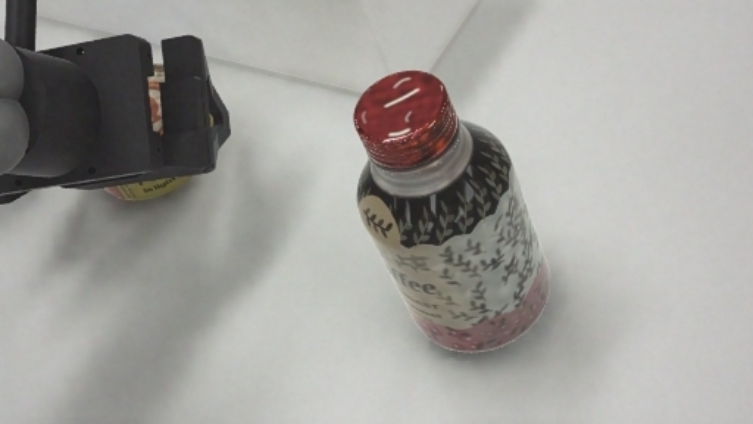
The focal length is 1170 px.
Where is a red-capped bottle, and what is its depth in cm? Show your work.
Position in the image: (472, 258)
Opposite edges: (387, 269), (529, 211)
Span in pixels = √((529 - 387)² + (269 - 211)²) = 153 px
Real span ≈ 6.2 cm
Depth = focal length · real span / span in pixels = 1170 · 6.2 / 153 = 47.4 cm
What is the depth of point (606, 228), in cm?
53.7
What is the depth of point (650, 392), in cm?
48.0
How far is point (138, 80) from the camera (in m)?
0.542
